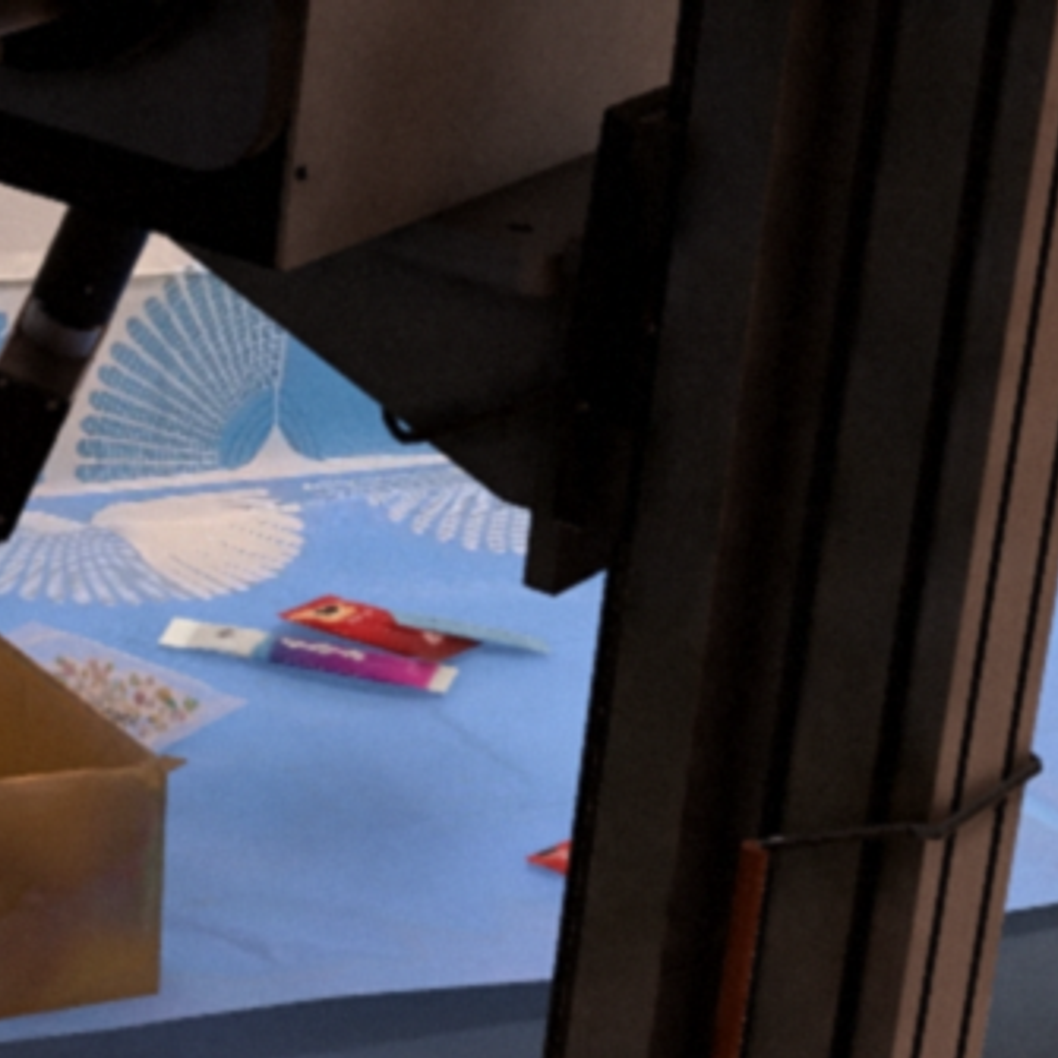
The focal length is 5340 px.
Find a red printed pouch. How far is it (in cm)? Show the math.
Location: (339, 614)
Edge pixels: (303, 606), (460, 652)
Size in pixels = √((460 - 303)² + (652 - 606)²) = 164 px
True size ≈ 9.6 cm
Distance = focal length · true size / size in pixels = 5340 · 9.6 / 164 = 312.6 cm
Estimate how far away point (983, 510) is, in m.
1.797
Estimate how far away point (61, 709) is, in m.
2.532
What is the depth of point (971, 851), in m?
1.879
